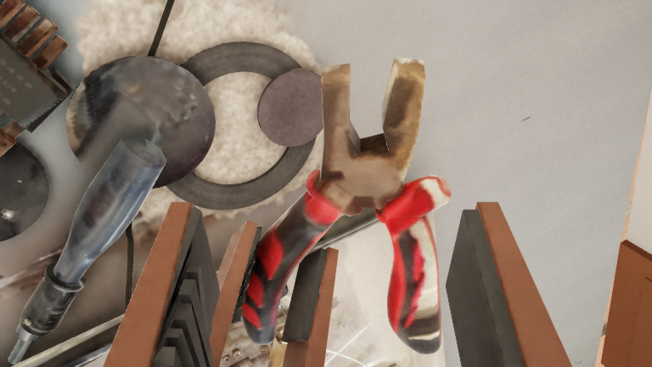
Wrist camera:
1. Does the small burner cap at column 294, row 116 appear on the left or right relative to the tool tip?
Left
2. Sideways move to line up with the screwdriver at column 125, row 185, please.
Left 121 mm
3. How far left/right must the TCP travel to sit in line with the black cord at column 127, row 234?
Left 133 mm
4. In order to align with pixel column 61, row 313, should the arm translate left or right?
Left
5. Which way is pixel column 77, row 250 from the gripper, left or right?
Left
6. Is the gap between the fingertips and pixel column 12, row 105 smaller than 100 mm?
No
